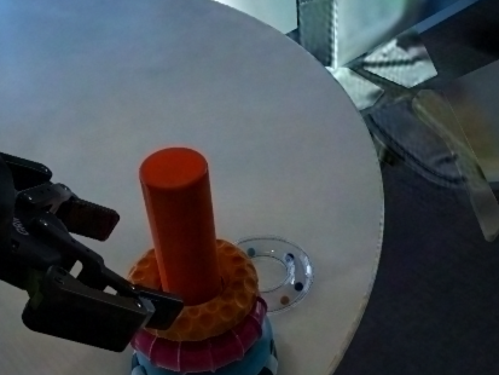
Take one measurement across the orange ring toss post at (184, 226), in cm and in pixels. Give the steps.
Actual span: about 3.8 cm
Edge pixels: (151, 230), (213, 223)
Span in pixels = sqrt((213 - 151)^2 + (230 - 223)^2) = 62 px
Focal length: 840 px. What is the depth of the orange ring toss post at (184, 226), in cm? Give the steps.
Distance = focal length * actual span / span in pixels = 840 * 3.8 / 62 = 51.5 cm
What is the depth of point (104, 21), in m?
1.01
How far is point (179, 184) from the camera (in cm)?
47.0
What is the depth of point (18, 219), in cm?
44.5
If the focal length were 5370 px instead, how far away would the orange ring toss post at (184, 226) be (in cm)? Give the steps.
Distance = focal length * actual span / span in pixels = 5370 * 3.8 / 62 = 329.1 cm
